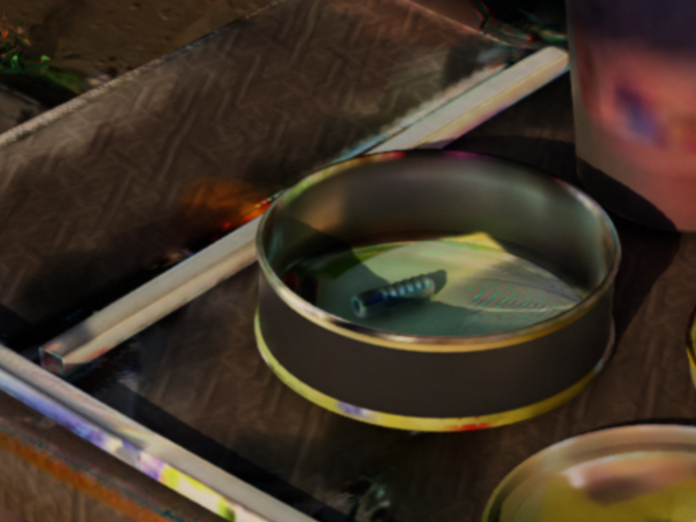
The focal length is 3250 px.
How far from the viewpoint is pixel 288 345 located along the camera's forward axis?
1140 mm

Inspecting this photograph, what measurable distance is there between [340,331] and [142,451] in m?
0.081

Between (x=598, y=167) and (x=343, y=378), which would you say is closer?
(x=343, y=378)

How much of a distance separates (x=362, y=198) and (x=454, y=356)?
0.126 metres

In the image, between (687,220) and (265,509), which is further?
(687,220)

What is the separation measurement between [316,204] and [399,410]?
11.5 cm

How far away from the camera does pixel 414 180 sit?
1221 mm

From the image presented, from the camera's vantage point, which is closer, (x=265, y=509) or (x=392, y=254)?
(x=265, y=509)

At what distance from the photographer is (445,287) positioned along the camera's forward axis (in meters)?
1.199

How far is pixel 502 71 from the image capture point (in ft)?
4.369

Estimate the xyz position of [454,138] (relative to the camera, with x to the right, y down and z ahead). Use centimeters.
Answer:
(4.3, -4.9, 129.8)

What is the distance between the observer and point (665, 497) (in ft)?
3.568

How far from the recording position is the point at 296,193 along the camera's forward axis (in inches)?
46.97

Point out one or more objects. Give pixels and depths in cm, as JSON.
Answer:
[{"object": "wall plug", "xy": [395, 297], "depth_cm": 118.0}, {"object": "shallow round tin", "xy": [447, 372], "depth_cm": 111.3}, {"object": "long off-white strip", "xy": [131, 438], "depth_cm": 109.8}]

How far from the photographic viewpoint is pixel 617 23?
1.198 meters

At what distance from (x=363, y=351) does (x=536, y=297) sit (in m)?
0.102

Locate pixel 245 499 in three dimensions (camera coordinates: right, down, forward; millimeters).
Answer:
(-34, 79, 1072)

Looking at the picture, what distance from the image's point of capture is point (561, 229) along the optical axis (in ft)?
3.956
